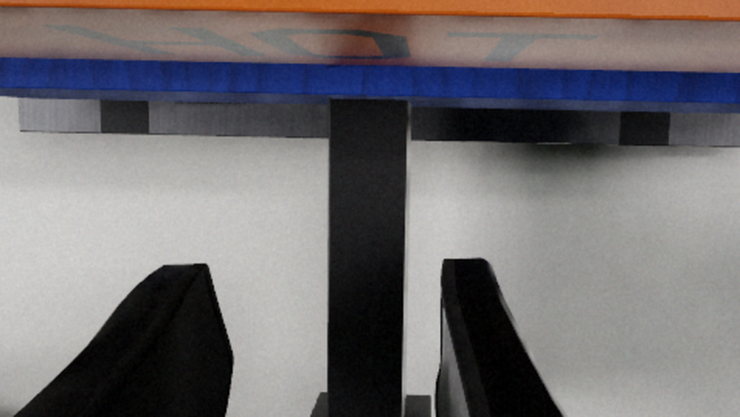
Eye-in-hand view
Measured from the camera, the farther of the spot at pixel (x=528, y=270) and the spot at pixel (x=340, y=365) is the spot at pixel (x=528, y=270).
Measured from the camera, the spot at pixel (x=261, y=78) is 3.6 in away.
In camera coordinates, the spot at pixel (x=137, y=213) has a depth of 6.2 in.
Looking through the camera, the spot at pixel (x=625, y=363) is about 6.0 in away.
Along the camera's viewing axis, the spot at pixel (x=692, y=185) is 5.7 in out.
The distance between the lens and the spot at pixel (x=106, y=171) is 6.1 in.
